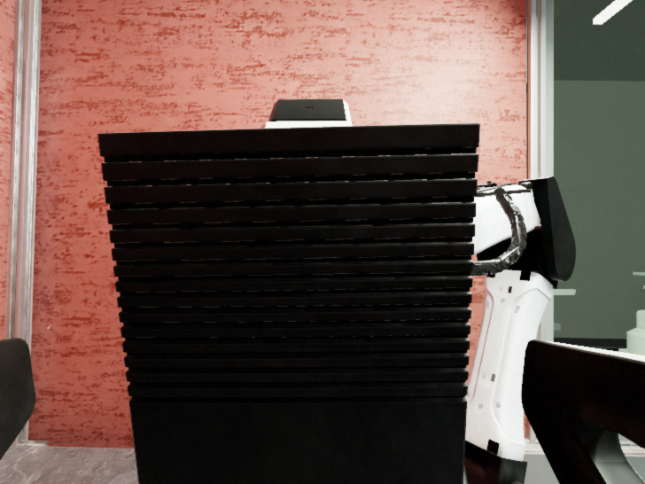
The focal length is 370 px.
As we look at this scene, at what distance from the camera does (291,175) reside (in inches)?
2.53

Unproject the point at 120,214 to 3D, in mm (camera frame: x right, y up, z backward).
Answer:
(-37, 5, -66)

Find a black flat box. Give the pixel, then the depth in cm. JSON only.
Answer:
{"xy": [335, 310], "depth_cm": 6.9}

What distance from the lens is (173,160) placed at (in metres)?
0.07

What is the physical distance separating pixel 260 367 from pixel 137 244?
0.03 metres

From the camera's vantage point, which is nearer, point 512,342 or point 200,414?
point 200,414

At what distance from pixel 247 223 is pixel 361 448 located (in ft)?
0.16

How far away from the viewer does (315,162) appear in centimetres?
6.4

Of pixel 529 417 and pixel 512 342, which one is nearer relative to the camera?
pixel 529 417

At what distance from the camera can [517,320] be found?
1.333 ft

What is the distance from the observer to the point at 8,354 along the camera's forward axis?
6.3 centimetres

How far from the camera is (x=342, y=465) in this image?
75mm

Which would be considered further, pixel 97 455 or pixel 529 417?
pixel 97 455

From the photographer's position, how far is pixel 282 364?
71 millimetres

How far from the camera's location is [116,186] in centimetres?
6.6

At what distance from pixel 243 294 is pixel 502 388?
406 mm

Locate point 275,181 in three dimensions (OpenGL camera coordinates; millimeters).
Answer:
(-9, 11, -66)
